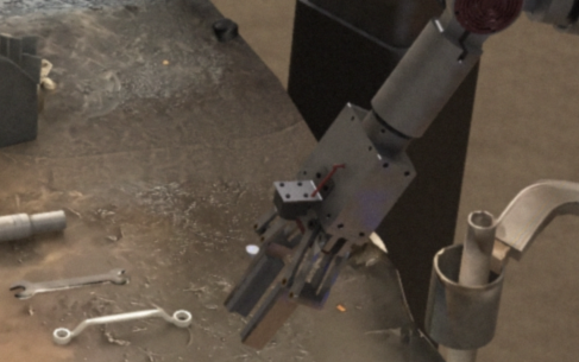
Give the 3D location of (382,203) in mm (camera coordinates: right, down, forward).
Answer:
(76, 19, 2450)

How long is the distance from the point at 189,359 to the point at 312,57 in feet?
2.266

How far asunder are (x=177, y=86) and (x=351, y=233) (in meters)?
0.573

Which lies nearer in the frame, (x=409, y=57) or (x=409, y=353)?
(x=409, y=57)

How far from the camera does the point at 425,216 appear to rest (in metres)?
3.371

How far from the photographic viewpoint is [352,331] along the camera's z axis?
2.698 metres

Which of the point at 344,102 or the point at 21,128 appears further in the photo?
the point at 344,102

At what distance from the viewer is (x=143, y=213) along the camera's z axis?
281.6 cm

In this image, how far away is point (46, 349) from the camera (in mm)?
2643

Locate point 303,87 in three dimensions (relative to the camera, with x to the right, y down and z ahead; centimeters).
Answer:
(1.6, -10.4, 329.3)

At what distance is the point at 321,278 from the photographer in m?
2.493

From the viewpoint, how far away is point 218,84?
299.7 cm

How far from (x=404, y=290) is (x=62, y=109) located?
2.047ft

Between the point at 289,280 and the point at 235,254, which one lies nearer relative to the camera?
the point at 289,280

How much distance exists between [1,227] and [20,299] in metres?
0.085

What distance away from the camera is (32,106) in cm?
287.1

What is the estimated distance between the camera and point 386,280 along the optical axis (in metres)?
2.745
